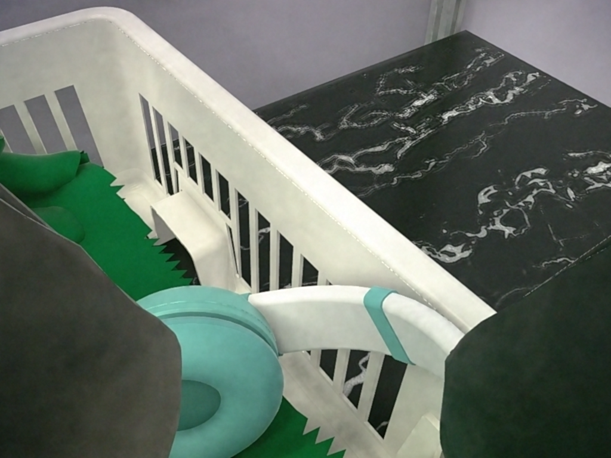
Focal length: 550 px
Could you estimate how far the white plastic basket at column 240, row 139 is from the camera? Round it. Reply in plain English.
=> The camera sees the white plastic basket at column 240, row 139 at a depth of 0.28 metres.
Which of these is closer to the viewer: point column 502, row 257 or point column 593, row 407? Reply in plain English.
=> For point column 502, row 257 versus point column 593, row 407, closer to the camera is point column 593, row 407.
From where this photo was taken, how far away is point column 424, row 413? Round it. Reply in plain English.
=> Seen from the camera, point column 424, row 413 lies at a depth of 0.23 metres.
